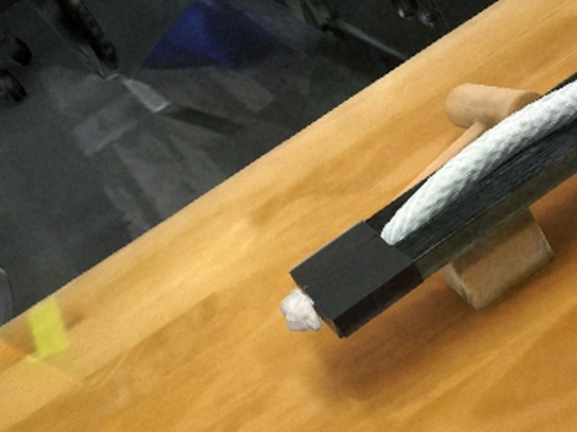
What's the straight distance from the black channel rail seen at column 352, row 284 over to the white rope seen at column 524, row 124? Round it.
12 cm.
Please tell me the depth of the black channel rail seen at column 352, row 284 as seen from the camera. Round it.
63 cm.
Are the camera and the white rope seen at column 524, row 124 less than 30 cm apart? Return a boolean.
False
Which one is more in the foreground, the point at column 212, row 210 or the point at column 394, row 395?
The point at column 394, row 395.
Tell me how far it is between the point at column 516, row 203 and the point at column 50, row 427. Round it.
33 cm.
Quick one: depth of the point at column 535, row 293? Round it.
65 cm.
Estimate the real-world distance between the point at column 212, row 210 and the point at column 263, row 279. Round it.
14 cm.
